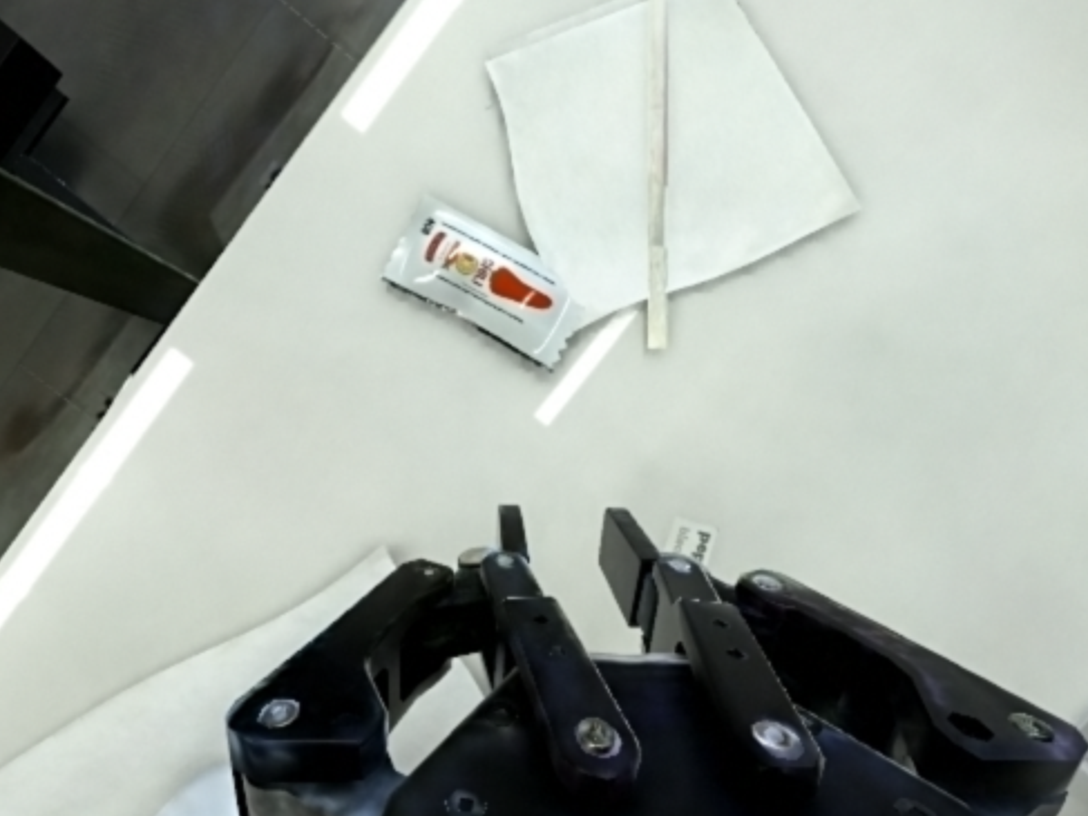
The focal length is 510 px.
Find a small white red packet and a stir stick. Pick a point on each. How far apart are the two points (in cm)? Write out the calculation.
Small white red packet: at (459, 269), depth ≈ 22.3 cm
Stir stick: at (660, 222), depth ≈ 22.6 cm
Offset across the image ≈ 9.2 cm
Depth offset = 22.6 − 22.3 = 0.3 cm
Total distance = √(offset across the image² + depth offset²) = √(9.2² + 0.3²) = 9.2 cm
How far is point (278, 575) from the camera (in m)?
0.244
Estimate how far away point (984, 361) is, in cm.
23.7
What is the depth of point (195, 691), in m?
0.243
